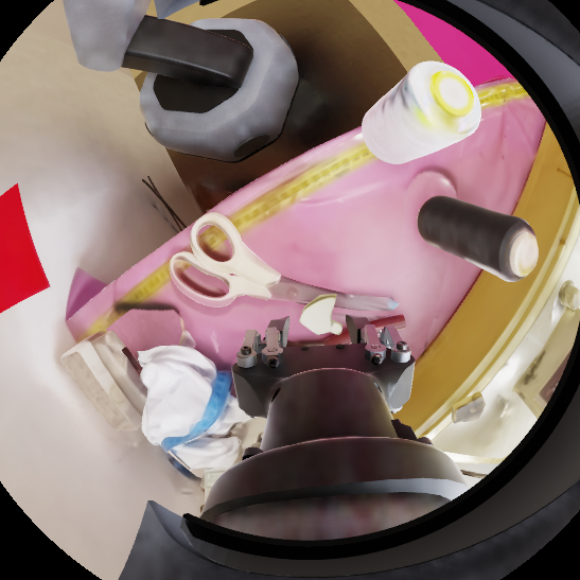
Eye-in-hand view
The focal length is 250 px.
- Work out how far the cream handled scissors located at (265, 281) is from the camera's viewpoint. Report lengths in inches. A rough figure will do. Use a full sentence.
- The range from the camera to the cream handled scissors located at (265, 281) is 9 inches.
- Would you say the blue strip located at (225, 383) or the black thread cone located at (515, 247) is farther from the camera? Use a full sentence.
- Comparing how far the blue strip located at (225, 383) and the black thread cone located at (515, 247) are from the camera, the farther is the blue strip.
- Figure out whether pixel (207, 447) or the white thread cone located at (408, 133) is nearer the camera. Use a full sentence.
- Of the white thread cone located at (408, 133) and pixel (207, 447), the shallower in depth is the white thread cone located at (408, 133).
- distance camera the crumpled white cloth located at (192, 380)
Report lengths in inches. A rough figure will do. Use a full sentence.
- From the lens, the crumpled white cloth located at (192, 380) is about 9 inches away.
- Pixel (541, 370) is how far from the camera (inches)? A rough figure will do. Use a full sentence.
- Relative to the camera, pixel (541, 370) sits at a depth of 6 inches.
